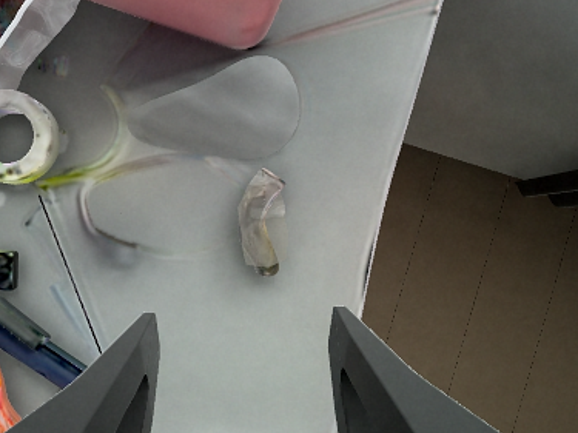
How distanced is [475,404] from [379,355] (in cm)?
106.2

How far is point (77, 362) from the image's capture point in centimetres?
20.2

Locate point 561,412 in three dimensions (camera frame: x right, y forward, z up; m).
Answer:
(0.583, 1.025, -0.422)

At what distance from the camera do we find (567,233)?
1043 millimetres

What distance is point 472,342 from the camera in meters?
1.01

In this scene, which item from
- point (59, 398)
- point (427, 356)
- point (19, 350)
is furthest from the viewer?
point (427, 356)

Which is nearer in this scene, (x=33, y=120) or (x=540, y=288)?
(x=33, y=120)

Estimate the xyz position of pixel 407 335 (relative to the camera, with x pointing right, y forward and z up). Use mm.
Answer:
(250, 996, -253)

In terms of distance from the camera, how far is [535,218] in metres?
1.04

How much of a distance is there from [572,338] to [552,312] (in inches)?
2.82

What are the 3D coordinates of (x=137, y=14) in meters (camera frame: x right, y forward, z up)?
(-0.069, 0.212, 0.092)

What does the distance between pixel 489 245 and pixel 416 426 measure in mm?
1042

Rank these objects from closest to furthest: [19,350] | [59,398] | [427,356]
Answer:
[59,398]
[19,350]
[427,356]

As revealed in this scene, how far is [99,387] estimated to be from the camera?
2.98 inches

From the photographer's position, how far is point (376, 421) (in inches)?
3.12

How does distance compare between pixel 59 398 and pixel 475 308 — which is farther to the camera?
pixel 475 308

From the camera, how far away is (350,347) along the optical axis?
0.310 feet

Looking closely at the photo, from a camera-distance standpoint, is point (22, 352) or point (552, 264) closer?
point (22, 352)

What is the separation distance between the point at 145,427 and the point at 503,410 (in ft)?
3.60

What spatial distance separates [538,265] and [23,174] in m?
1.06

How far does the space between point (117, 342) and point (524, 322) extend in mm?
1095

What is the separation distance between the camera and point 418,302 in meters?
1.00

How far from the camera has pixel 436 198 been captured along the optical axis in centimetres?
101.5
